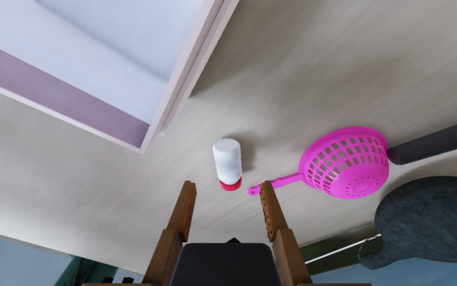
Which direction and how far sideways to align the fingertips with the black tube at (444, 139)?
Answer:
Approximately 162 mm right.
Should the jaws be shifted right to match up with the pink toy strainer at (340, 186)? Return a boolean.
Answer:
true
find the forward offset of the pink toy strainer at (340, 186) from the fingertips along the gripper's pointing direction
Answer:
The pink toy strainer at (340, 186) is 6 mm ahead.
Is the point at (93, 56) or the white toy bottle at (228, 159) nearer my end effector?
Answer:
That's the white toy bottle at (228, 159).
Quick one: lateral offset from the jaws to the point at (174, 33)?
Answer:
Just about 30 mm left.
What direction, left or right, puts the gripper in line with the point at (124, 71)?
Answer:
I'm going with left.
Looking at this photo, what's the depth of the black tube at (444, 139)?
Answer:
Close to 117 mm.
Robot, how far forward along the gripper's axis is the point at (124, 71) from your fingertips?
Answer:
Roughly 15 mm ahead of the tips.
